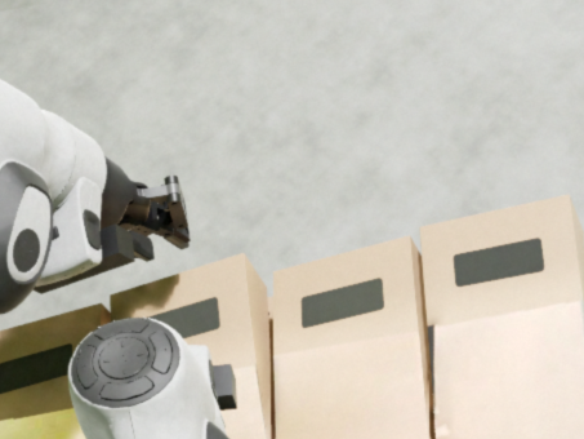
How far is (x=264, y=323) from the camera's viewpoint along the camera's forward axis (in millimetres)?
1360

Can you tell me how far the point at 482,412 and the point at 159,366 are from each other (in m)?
0.388

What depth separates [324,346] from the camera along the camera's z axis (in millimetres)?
1304

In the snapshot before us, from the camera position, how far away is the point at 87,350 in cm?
94.2

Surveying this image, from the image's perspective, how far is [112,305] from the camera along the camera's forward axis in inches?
54.58

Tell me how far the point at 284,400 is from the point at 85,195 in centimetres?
25.9

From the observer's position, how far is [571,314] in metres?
1.231

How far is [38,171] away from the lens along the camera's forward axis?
113.9cm

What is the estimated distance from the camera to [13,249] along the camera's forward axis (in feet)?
3.574

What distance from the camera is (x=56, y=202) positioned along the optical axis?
117.5 cm

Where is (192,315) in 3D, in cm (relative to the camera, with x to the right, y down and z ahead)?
(-8.8, 8.5, 134.4)

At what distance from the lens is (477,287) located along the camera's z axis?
50.07 inches

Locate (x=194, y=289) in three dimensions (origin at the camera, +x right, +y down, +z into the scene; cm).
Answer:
(-8.8, 6.3, 135.6)

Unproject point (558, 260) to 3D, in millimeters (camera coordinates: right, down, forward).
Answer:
(218, 33, 1252)

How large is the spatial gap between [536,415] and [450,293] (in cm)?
12.9

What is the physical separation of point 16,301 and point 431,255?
376 mm

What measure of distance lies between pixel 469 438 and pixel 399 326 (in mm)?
115
